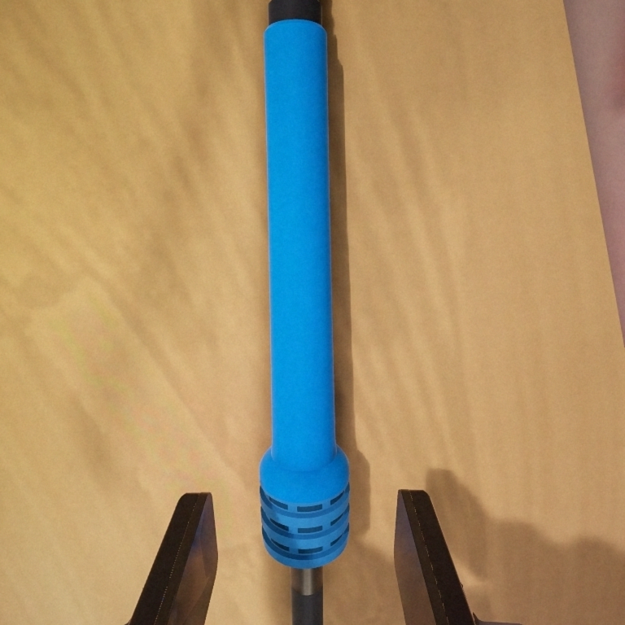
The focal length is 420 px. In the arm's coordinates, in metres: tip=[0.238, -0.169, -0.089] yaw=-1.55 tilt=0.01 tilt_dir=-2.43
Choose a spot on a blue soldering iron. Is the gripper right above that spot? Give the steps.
Blue soldering iron: at (296, 454)
Spot straight below the gripper: (305, 501)
Offset right in the picture ≈ -0.002 m
Offset up in the picture ≈ 0.010 m
Picture right, in the arm's axes = (cos(yaw), sin(yaw)) = (cos(-1.55), sin(-1.55)) = (0.021, -1.000)
Picture up, in the arm's axes = (-sin(yaw), cos(yaw)) = (1.000, 0.021)
Move = offset right × picture right + offset up × picture up = -0.002 × (0.021, -1.000) + 0.010 × (1.000, 0.021) = (0.010, 0.002) m
Target = tip + move = (0.238, -0.169) + (0.010, 0.002) = (0.248, -0.167) m
Length of the move = √(0.010² + 0.002²) = 0.010 m
Lined up (within 0.02 m)? 0.010 < 0.02, so yes
